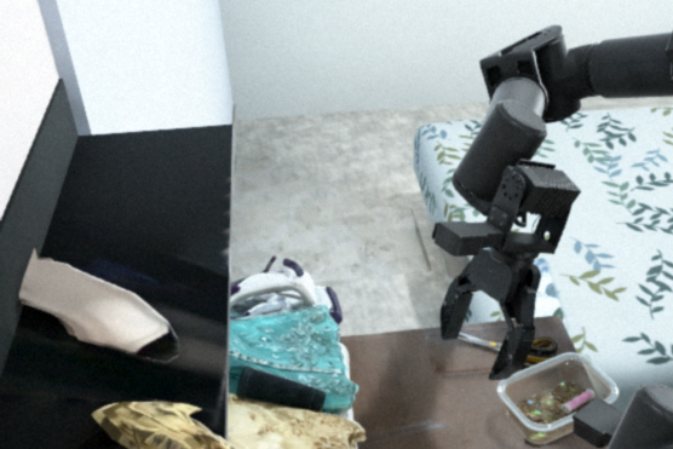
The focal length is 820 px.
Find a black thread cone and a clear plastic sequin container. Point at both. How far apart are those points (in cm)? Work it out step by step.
Black thread cone: pixel (286, 395), depth ≈ 107.9 cm
Clear plastic sequin container: pixel (587, 370), depth ≈ 120.5 cm
Offset in the image plane ≈ 42.9 cm
Depth offset = 120.5 - 107.9 = 12.6 cm
Straight-line distance = √(offset in the image plane² + depth offset²) = √(42.9² + 12.6²) = 44.7 cm
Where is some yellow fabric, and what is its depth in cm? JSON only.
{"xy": [173, 432], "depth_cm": 71.6}
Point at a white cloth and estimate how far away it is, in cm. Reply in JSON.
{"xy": [124, 312], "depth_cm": 87.9}
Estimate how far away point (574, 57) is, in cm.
119.3
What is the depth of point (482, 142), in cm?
101.8
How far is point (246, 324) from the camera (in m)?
1.216
